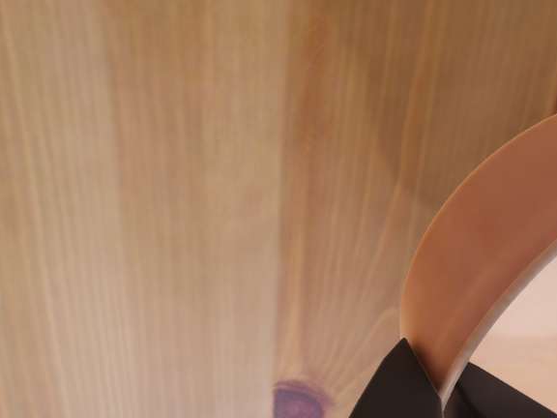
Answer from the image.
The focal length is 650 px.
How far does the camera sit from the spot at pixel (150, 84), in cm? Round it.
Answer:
Around 17cm.
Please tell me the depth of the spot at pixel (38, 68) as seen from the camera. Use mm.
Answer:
I'd estimate 157mm.
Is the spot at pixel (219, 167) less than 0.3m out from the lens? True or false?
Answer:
True.
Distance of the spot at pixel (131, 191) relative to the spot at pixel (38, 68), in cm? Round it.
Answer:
4cm
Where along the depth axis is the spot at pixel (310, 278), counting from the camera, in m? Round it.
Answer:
0.21m, roughly.
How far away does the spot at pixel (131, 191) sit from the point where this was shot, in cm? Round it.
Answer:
Estimated at 18cm.
